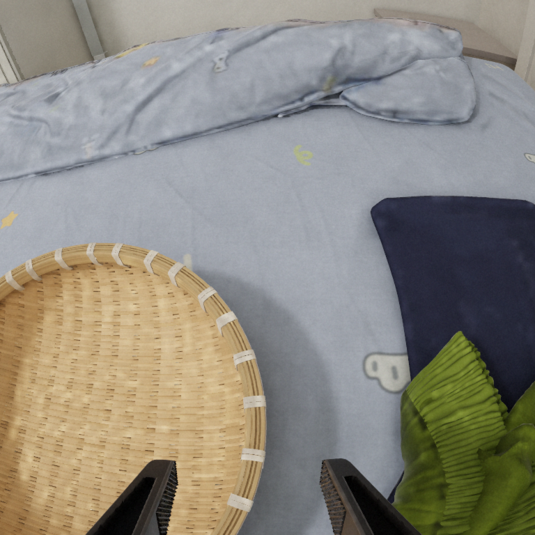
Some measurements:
- I'm teleoperating. How do I nudge the gripper in its own frame to get to the spot at pixel (426, 509)? A rough figure will do. Reply in plain English.
- The displacement from the fingertips to the spot at pixel (426, 509) in the end-effector frame is 9 centimeters right, 6 centimeters down and 4 centimeters forward.
- The spot at pixel (386, 454): still ahead of the fingertips after they advance 5 centimeters in the direction they face? (Y/N)
- Y.
- In which direction and by how much should the end effector translate sideways to align with the spot at pixel (386, 454)? A rough figure will do. Reply in plain English.
- The left/right gap between the gripper fingers and the spot at pixel (386, 454) measures 10 centimeters right.
